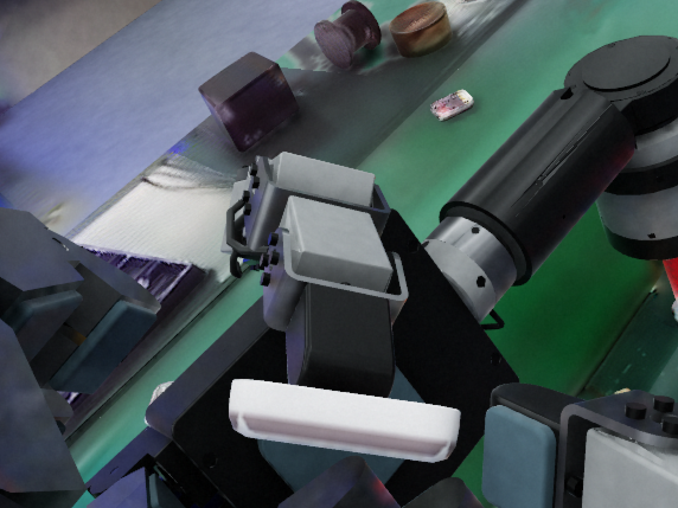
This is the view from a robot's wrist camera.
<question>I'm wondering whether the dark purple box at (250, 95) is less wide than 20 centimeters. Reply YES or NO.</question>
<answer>YES</answer>
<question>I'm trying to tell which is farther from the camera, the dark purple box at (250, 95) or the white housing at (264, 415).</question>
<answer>the dark purple box</answer>
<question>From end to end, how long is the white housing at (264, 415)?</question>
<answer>about 5.0 centimeters</answer>
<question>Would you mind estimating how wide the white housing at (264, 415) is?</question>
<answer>about 1.2 centimeters</answer>
